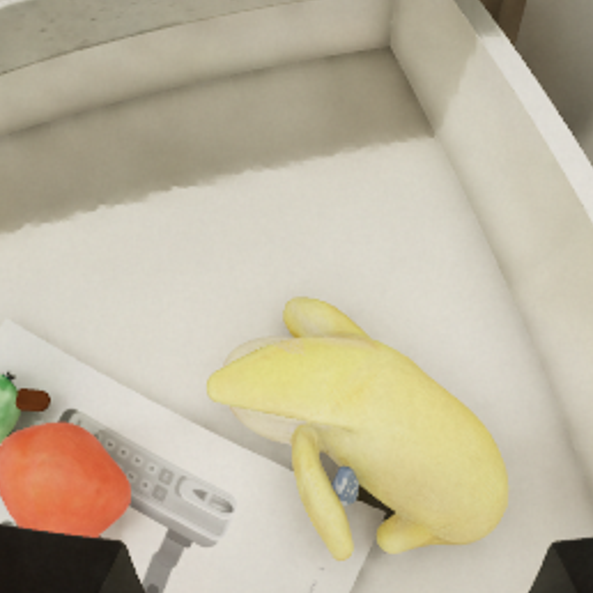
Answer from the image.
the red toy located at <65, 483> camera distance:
20.4 cm
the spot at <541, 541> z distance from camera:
23.1 cm
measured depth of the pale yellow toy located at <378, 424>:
20.7 cm
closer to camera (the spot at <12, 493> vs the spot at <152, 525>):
the spot at <12, 493>
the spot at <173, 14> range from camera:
19.7 cm
